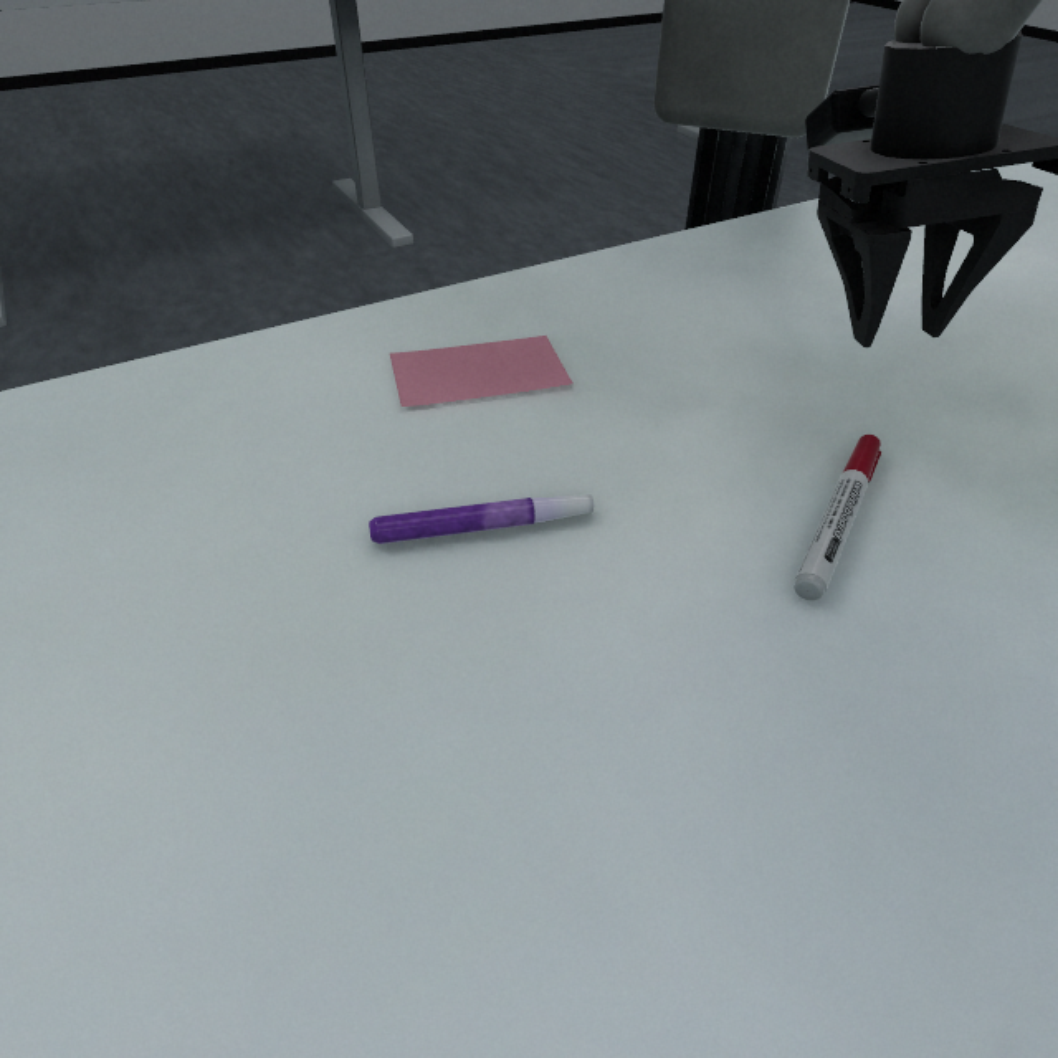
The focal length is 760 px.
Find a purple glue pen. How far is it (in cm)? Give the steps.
Location: (399, 523)
Edge pixels: (370, 531), (533, 510)
Size in the image = sqrt((533 - 370)^2 + (531 - 510)^2) = 164 px
Real size ≈ 9.1 cm
Depth = focal length * real size / size in the image = 760 * 9.1 / 164 = 42.2 cm
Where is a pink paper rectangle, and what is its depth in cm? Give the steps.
Location: (503, 372)
Edge pixels: (395, 380), (560, 361)
Size in the image = sqrt((560 - 395)^2 + (380 - 361)^2) = 166 px
Real size ≈ 12.2 cm
Depth = focal length * real size / size in the image = 760 * 12.2 / 166 = 55.9 cm
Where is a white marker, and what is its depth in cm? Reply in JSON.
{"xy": [837, 519], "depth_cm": 42.1}
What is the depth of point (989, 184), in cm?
36.4
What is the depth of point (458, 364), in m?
0.57
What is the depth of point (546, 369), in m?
0.56
